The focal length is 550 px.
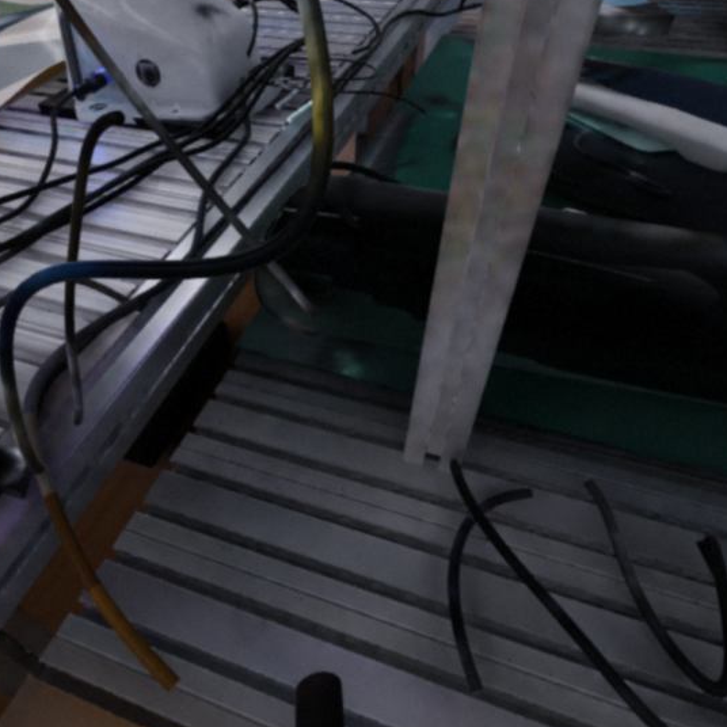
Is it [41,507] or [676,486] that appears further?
[676,486]

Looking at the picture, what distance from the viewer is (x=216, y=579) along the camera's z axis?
0.845ft

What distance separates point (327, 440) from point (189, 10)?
40.3 cm

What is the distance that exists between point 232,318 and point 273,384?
1.10m

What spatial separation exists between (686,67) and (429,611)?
0.76m

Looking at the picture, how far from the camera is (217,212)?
15.58 inches

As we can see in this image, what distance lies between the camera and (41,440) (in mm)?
265

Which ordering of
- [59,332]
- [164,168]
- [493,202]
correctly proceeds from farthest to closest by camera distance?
[164,168], [59,332], [493,202]

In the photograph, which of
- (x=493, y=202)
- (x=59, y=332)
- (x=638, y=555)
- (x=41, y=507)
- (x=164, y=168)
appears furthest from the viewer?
(x=164, y=168)

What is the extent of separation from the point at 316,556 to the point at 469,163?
0.19 meters

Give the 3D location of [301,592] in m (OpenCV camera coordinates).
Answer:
(-0.030, 0.106, 0.258)

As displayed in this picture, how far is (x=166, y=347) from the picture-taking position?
1.019 feet

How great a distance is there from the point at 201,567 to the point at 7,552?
0.09 m

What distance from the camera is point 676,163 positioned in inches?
20.55

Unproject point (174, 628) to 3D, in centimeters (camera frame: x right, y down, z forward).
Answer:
(-8.5, 11.8, 24.2)

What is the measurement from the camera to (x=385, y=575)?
264 mm

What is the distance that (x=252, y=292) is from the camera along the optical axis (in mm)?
1474

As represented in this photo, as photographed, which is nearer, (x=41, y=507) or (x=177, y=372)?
(x=41, y=507)

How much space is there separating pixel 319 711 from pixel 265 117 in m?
0.49

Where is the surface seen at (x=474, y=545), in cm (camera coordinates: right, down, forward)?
(5.2, 8.9, 27.7)

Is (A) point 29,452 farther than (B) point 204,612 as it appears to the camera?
No

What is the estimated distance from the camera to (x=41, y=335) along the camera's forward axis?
30.2 cm

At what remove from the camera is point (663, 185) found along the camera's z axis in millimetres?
497
